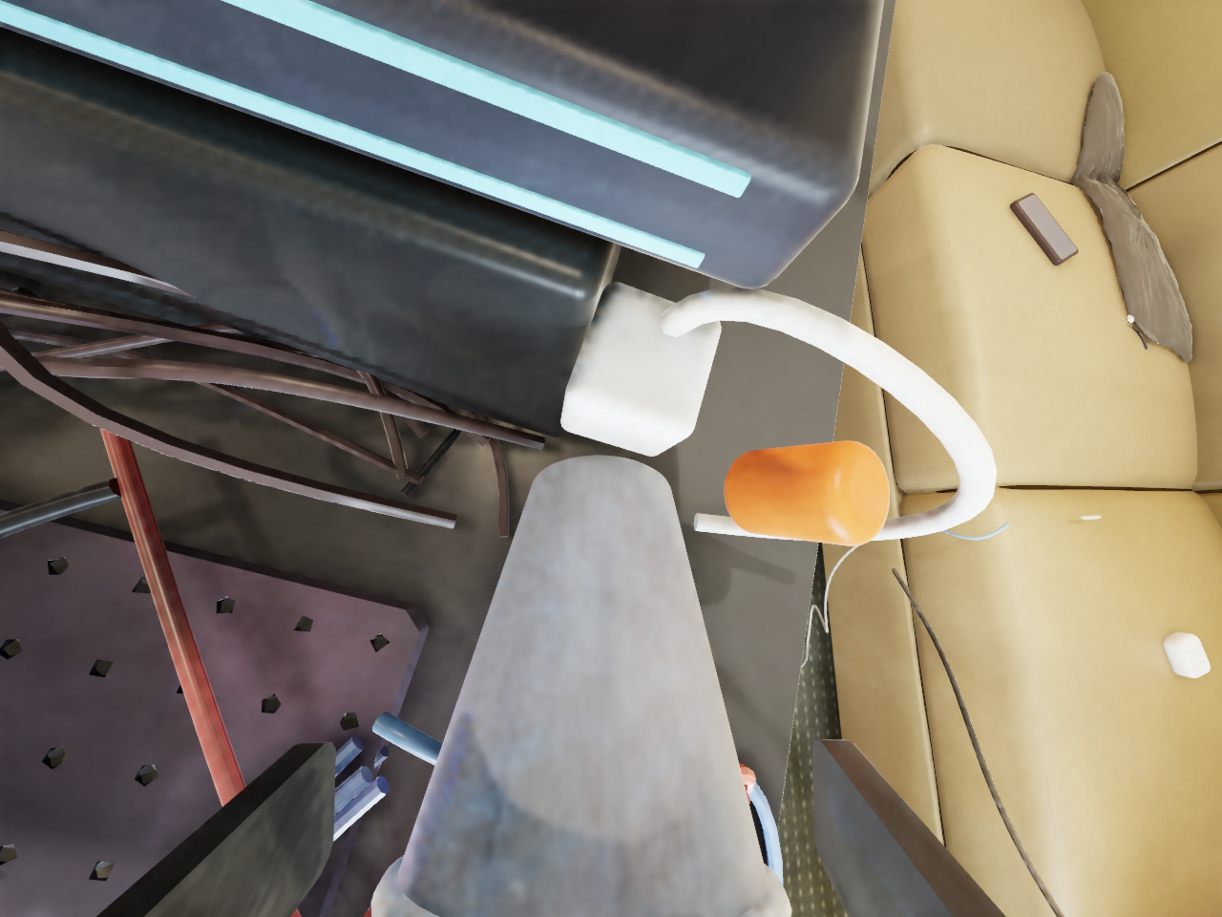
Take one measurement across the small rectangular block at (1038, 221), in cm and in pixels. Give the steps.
Actual span ≈ 12.3 cm
Opposite edges: (1020, 197), (1067, 259)
Span in the image = √((1067 − 1020)² + (259 − 197)²) = 78 px
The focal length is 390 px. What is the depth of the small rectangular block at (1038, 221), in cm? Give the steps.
Depth = focal length × actual span / span in the image = 390 × 12.3 / 78 = 61.5 cm
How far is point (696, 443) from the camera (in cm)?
18.5
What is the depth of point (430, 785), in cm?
8.8
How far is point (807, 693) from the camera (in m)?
0.907
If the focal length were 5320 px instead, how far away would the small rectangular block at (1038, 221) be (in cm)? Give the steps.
Depth = focal length × actual span / span in the image = 5320 × 12.3 / 78 = 838.9 cm
